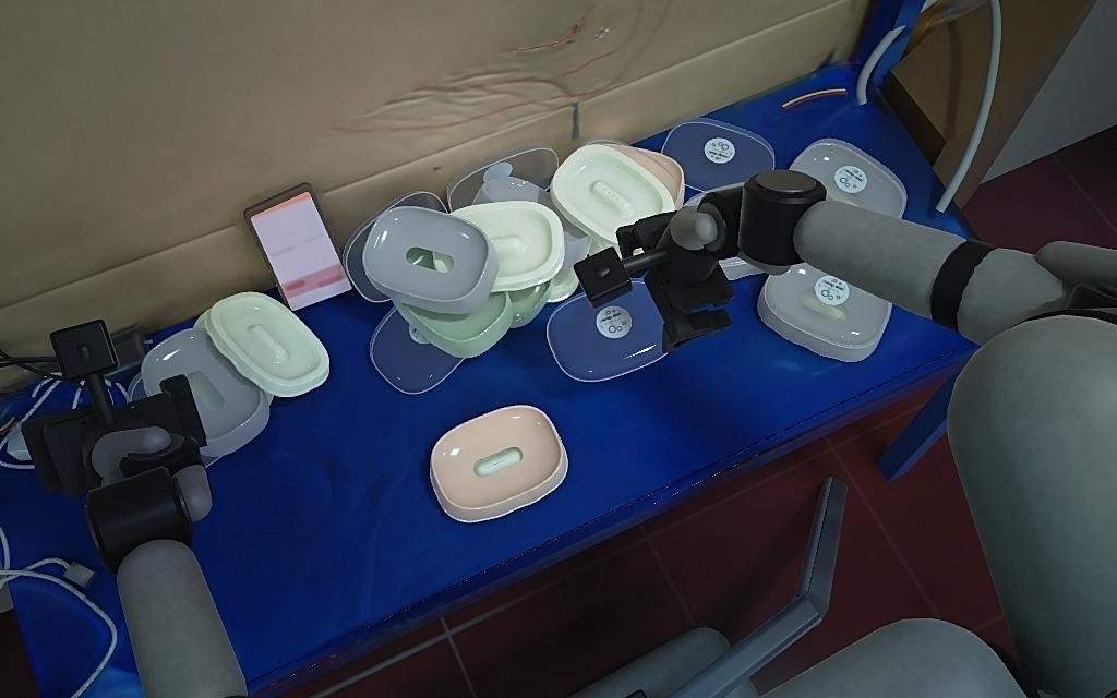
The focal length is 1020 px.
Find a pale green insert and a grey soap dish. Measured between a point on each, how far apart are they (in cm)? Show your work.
Pale green insert: pixel (229, 324), depth ~ 107.4 cm
Grey soap dish: pixel (445, 237), depth ~ 104.9 cm
Gap in the image plane ~ 24.8 cm
Depth gap = 107.4 - 104.9 = 2.5 cm
Total distance = sqrt(gap in the image plane**2 + depth gap**2) = sqrt(24.8**2 + 2.5**2) = 24.9 cm
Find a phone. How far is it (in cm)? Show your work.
Position in the image: (299, 235)
Edge pixels: (266, 264), (332, 233)
Apparent size = sqrt((332 - 266)**2 + (264 - 233)**2) = 73 px
True size ~ 7.5 cm
Depth = focal length * true size / apparent size = 1020 * 7.5 / 73 = 104.8 cm
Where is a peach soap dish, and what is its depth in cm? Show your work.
Position in the image: (541, 447)
Edge pixels: (435, 488), (559, 436)
Apparent size = sqrt((559 - 435)**2 + (488 - 436)**2) = 134 px
True size ~ 13.5 cm
Depth = focal length * true size / apparent size = 1020 * 13.5 / 134 = 102.8 cm
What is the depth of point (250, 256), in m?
1.08
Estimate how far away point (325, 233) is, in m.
1.06
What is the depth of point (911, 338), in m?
1.11
